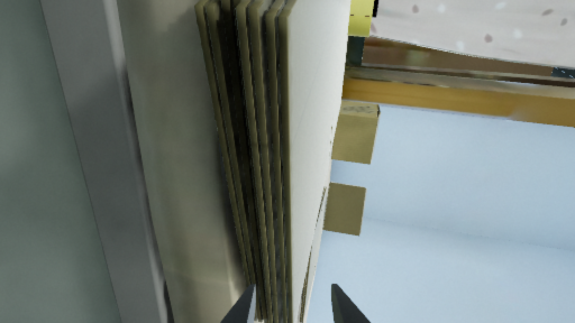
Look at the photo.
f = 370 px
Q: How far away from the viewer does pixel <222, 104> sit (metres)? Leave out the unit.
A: 0.130
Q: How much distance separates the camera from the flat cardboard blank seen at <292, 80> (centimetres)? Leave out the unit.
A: 11.9
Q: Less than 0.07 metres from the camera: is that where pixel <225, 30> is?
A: No.
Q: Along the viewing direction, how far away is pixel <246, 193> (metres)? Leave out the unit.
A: 0.167
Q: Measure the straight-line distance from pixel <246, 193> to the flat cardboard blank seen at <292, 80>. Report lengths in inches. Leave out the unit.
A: 2.6
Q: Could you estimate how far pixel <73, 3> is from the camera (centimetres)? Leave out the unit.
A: 15.7
